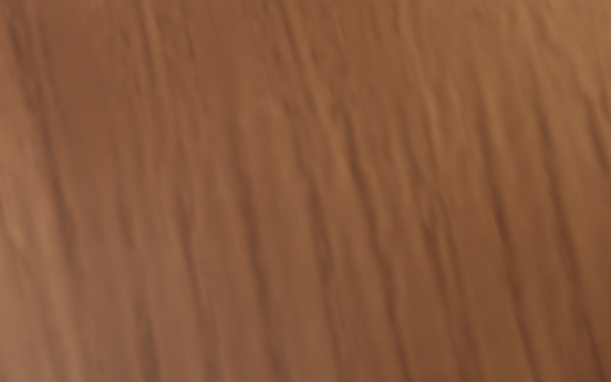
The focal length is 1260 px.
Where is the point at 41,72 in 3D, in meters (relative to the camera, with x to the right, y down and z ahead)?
(-0.026, -0.012, 0.121)

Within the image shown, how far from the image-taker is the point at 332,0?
0.406 feet

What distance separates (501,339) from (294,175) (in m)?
0.024

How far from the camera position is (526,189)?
12.0 centimetres

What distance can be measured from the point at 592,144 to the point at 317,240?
2.8 cm

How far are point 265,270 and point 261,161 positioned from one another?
11mm

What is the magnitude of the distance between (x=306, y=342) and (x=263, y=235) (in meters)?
0.011

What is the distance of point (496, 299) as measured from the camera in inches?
4.62

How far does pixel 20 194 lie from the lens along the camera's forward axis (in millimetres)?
119

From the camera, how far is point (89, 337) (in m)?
0.116

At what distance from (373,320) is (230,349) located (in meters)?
0.013

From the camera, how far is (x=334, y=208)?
0.119 metres

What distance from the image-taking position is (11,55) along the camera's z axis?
12.2cm

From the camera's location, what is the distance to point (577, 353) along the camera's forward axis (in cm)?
11.7

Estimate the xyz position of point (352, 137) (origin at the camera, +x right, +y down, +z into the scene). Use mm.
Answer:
(4, -5, 121)

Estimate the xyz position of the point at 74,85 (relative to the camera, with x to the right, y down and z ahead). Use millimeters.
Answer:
(-23, -10, 121)

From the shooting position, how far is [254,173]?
120mm

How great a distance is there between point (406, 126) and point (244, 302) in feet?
0.075
